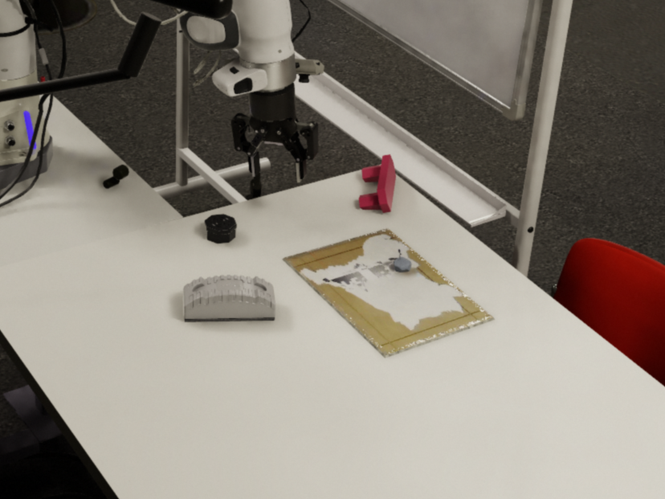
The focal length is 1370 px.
Question: How far is the red bracket @ [367, 202] away from the black octagonal container @ [225, 226] in feet? Tell me briefly.
Answer: I'd say 0.9 feet.

Question: How far from the camera would you say the red bracket @ [367, 202] is in feet? Tell me briefly.
Answer: Somewhere near 7.8 feet.

Question: what depth is the grey arched block @ [226, 292] at
Report lengths in feet. Tell me briefly.
Answer: Approximately 6.8 feet.

Question: Straight-line distance, the grey arched block @ [226, 292] to the brown board @ [405, 312] in feet? Tell me briefly.
Answer: Roughly 0.9 feet in a straight line.

Question: Tell me which of point [548, 211] and the black octagonal container @ [225, 226] is more distant from the lens. Tell me briefly.
Answer: Point [548, 211], it's more distant.

Question: Please give distance of point [427, 138] from point [6, 199]. Report lengths in feet. Tell me briefly.
Answer: They're about 6.8 feet apart.

Question: Hey, which is nearer the camera, the brown board @ [405, 312] or point [427, 138]? Tell me briefly.
Answer: Going with the brown board @ [405, 312].

